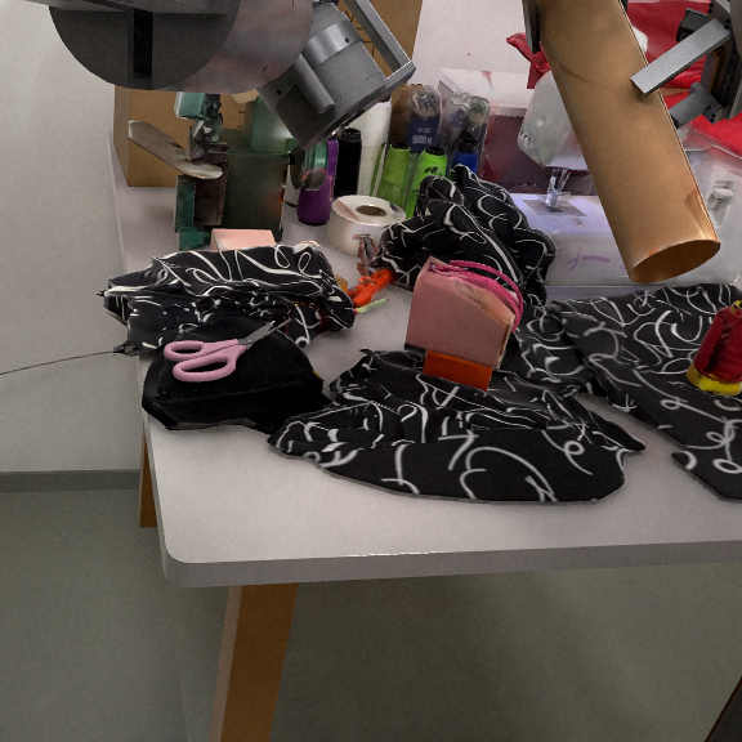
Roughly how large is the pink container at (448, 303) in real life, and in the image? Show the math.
Real span ≈ 10.7 cm
Edge pixels: (412, 295), (517, 324)
Apparent span = √((517 - 412)² + (324 - 295)²) = 109 px
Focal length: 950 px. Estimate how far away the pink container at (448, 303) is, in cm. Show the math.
Distance from the camera = focal length × real span / apparent span = 950 × 10.7 / 109 = 93.3 cm
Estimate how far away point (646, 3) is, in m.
1.224
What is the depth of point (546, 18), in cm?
87.3
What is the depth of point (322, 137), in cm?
70.0
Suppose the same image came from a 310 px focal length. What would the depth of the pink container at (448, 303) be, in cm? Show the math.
Distance from the camera = focal length × real span / apparent span = 310 × 10.7 / 109 = 30.4 cm
